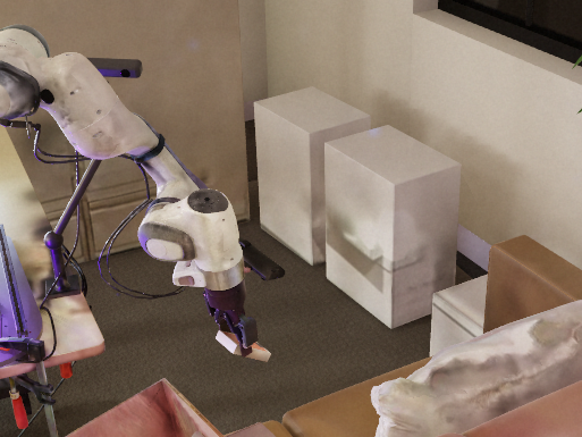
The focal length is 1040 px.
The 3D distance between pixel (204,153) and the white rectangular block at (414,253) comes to 95 cm.
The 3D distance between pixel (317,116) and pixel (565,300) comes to 153 cm.
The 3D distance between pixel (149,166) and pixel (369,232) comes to 151 cm.
